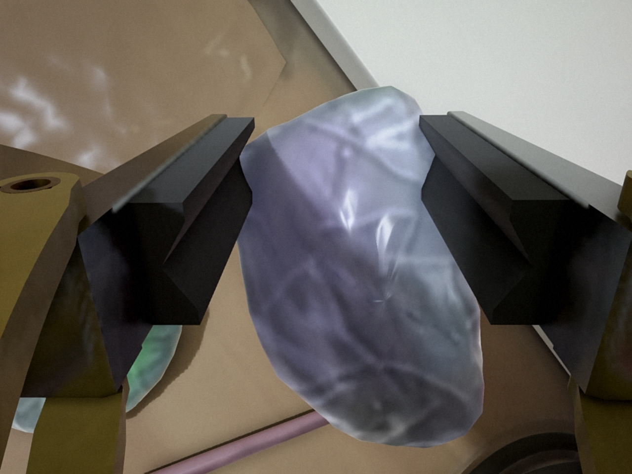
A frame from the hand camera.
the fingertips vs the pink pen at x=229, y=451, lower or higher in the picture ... higher
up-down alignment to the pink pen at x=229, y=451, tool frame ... down: 5.1 inches
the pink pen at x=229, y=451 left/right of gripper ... left
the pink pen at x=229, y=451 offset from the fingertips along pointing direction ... 0.3 inches
